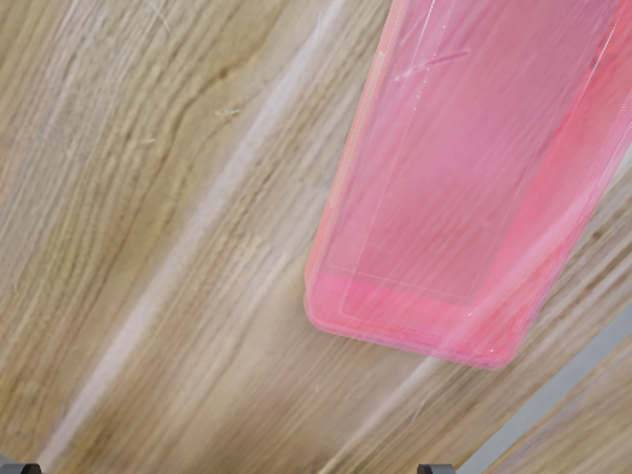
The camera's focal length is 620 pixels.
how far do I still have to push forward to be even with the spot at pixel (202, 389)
22 cm
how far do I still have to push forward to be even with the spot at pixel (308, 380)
22 cm
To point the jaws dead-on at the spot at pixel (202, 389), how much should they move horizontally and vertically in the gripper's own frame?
3 cm left; 14 cm down
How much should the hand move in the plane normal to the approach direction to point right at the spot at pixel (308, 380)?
4 cm right; 14 cm down
